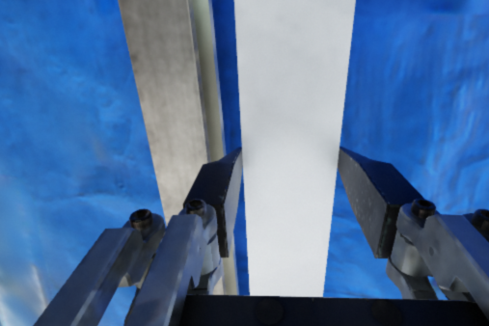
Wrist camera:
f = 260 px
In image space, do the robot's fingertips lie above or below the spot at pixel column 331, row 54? below
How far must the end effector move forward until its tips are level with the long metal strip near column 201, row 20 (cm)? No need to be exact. 5 cm
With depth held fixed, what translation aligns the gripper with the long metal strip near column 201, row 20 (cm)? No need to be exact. left by 5 cm and up by 6 cm
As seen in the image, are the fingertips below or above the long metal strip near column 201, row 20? below
